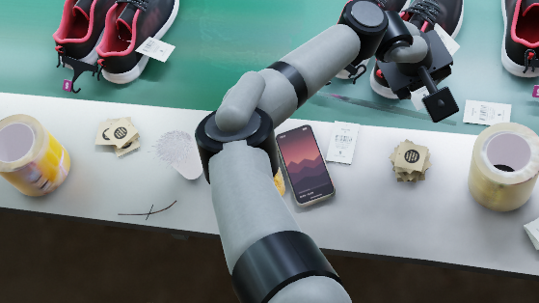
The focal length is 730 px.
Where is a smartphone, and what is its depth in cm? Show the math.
Location: (299, 171)
Edges: (286, 172), (323, 158)
Apparent size = √((323 − 286)² + (172 − 158)²) = 40 px
Physical size ≈ 7.0 cm
Distance from the camera = focal length × physical size / apparent size = 730 × 7.0 / 40 = 127.8 cm
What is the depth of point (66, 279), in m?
2.099
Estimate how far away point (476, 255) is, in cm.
120.0
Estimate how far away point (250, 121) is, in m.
0.803
